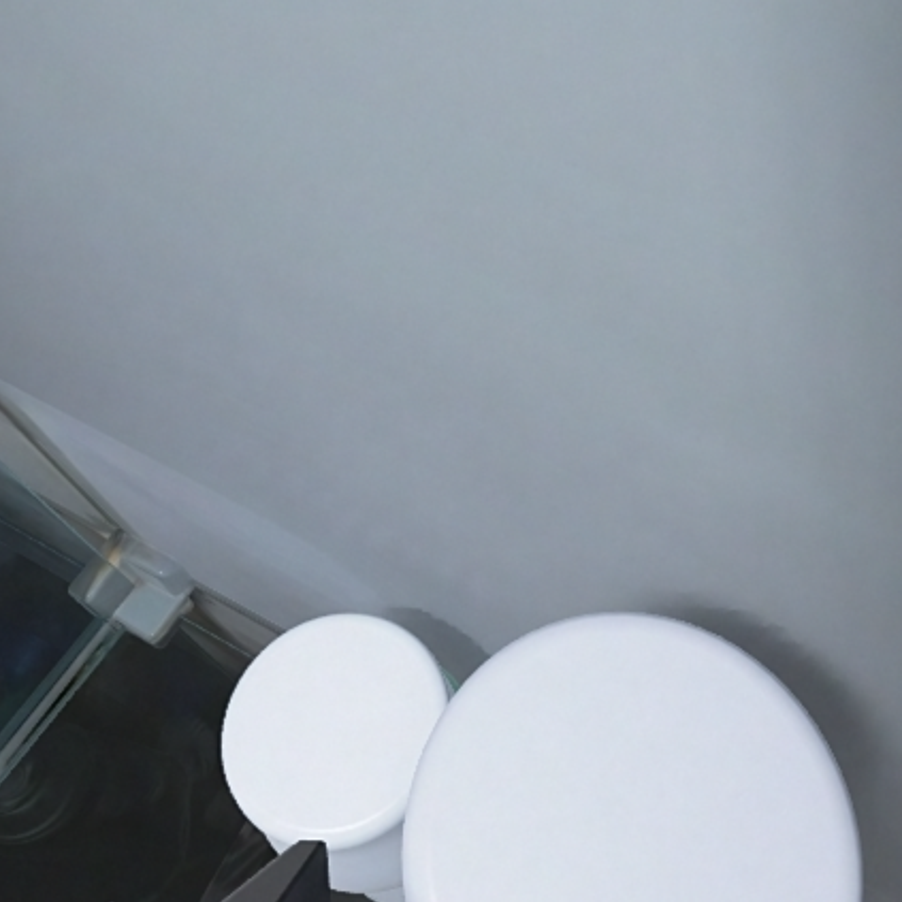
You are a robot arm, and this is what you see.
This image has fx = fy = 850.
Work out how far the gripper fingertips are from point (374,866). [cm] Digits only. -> 10.9
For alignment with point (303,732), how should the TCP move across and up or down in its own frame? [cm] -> left: 5.6 and down: 3.2
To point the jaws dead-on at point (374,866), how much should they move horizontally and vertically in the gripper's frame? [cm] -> left: 4.4 and down: 6.5
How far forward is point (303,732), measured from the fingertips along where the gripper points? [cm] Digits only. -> 7.5
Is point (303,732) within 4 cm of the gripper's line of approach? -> no
